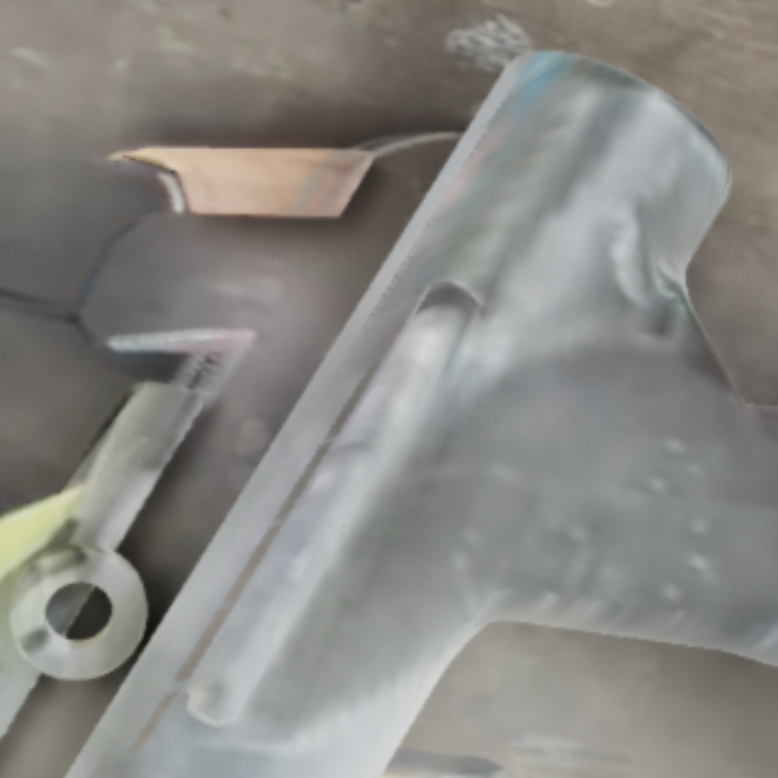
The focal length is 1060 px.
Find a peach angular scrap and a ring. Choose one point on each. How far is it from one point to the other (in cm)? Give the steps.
Peach angular scrap: at (271, 190), depth ≈ 22.8 cm
Ring: at (103, 647), depth ≈ 22.0 cm
Gap across the image ≈ 10.2 cm
Depth gap = 22.8 - 22.0 = 0.8 cm
Distance = √(gap across the image² + depth gap²) = √(10.2² + 0.8²) = 10.2 cm
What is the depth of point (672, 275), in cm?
19.5
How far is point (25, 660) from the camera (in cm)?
22.3
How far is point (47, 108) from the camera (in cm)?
22.3
